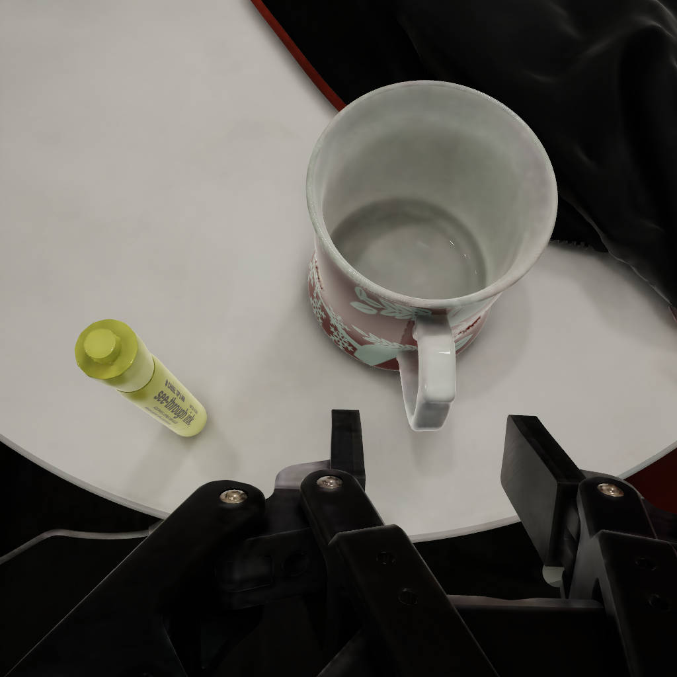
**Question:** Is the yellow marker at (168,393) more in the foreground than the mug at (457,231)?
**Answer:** Yes

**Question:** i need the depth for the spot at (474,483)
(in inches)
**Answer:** 11.0

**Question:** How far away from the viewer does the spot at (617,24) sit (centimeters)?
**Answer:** 29.2

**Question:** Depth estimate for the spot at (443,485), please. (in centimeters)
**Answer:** 28.0

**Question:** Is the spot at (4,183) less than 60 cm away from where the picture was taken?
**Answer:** Yes

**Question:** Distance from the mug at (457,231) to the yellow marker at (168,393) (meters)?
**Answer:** 0.168

